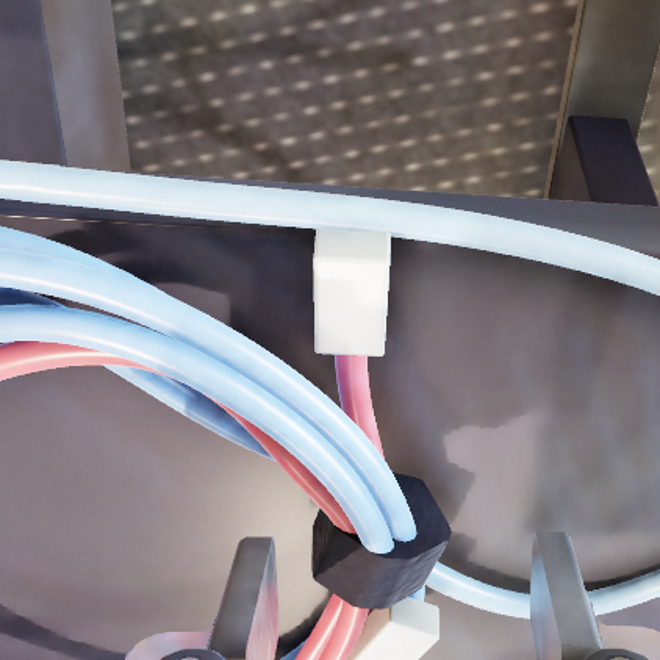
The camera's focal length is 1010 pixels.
Which of these is closer to the viewer: pixel [143, 534] or pixel [631, 343]? Answer: pixel [631, 343]
is the camera less than 40 cm away from pixel [152, 308]
True or false? Answer: True
How far does the camera sit from pixel [427, 546] (cm)? Answer: 18.8
camera distance: pixel [282, 169] less than pixel [534, 285]? True or false? Answer: False
Along the viewing direction, how far away is pixel [293, 410] (cm)? Answer: 16.5
What's the spatial distance between pixel [143, 534] and pixel [534, 285] (cm)? Answer: 10.1
